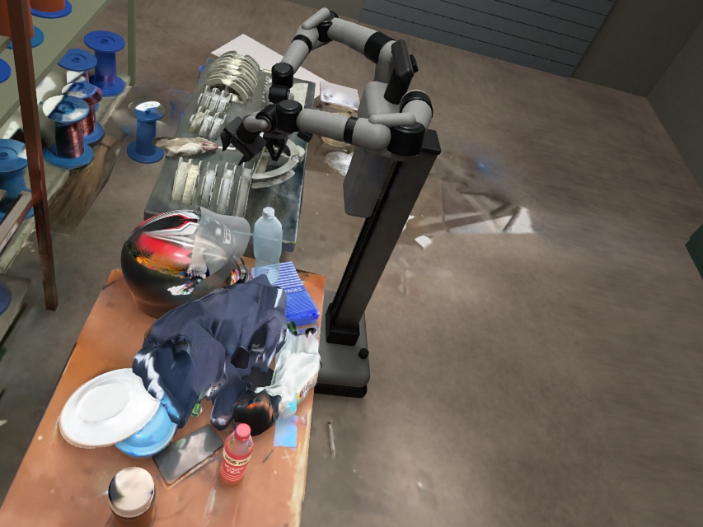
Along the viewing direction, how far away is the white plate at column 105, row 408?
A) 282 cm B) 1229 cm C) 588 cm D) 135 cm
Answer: D) 135 cm
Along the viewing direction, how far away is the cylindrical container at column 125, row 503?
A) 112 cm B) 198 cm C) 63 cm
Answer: A) 112 cm
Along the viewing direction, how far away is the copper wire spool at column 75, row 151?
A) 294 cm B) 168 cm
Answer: A) 294 cm
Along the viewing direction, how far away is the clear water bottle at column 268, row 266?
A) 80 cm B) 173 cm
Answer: B) 173 cm
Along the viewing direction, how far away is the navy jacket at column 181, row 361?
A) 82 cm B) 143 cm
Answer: B) 143 cm
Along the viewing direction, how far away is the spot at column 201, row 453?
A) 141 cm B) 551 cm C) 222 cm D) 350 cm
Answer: A) 141 cm
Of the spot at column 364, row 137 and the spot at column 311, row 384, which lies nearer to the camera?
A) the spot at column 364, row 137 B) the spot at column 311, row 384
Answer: A) the spot at column 364, row 137
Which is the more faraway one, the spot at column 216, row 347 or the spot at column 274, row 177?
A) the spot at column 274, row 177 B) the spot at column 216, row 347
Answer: A) the spot at column 274, row 177
